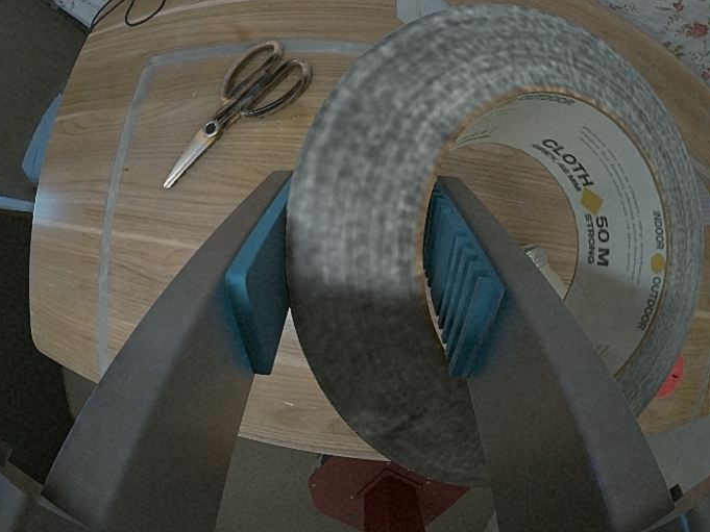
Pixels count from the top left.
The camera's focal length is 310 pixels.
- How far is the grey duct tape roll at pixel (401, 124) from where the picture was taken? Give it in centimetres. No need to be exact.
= 6
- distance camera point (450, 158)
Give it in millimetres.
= 298
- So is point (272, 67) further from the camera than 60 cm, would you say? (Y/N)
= N
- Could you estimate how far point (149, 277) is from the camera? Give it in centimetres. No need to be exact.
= 31
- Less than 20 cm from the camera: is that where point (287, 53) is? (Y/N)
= N
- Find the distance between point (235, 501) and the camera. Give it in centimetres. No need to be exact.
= 123
